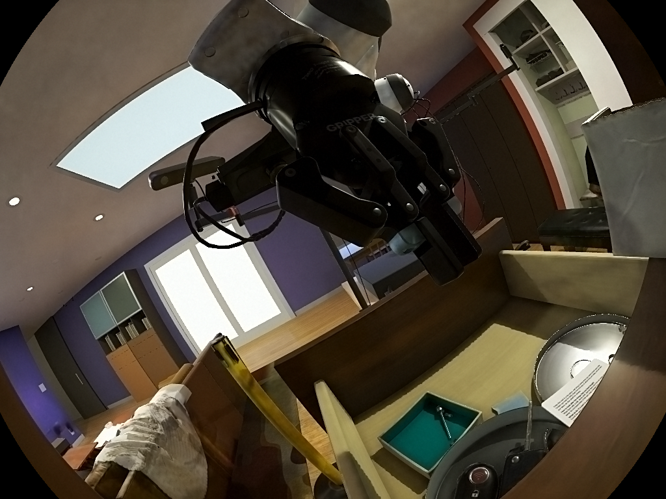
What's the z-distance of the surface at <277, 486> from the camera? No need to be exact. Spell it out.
Forty inches.
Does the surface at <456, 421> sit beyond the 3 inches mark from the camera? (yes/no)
Yes.
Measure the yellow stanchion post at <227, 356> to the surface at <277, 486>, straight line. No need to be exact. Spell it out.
Forty-two inches.
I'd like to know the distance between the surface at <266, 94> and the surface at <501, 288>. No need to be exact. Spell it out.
Fourteen inches.
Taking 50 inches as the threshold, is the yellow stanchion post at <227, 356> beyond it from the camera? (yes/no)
No.
